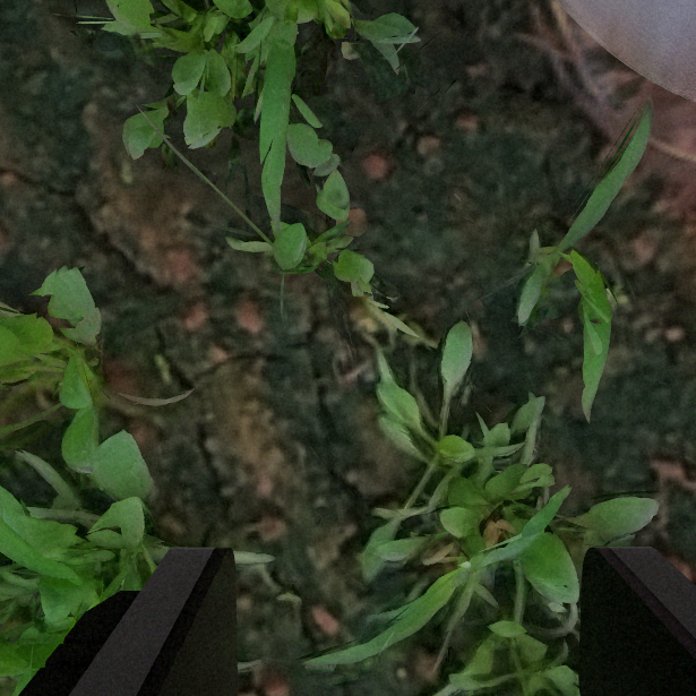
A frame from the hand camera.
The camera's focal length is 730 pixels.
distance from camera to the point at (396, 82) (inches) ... 12
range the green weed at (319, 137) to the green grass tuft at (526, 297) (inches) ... 4
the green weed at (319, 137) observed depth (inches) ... 12
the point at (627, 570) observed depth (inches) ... 3
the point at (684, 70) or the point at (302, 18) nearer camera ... point at (684, 70)
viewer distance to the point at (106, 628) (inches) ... 3
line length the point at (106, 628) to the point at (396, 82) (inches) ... 11
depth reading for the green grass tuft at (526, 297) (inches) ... 11
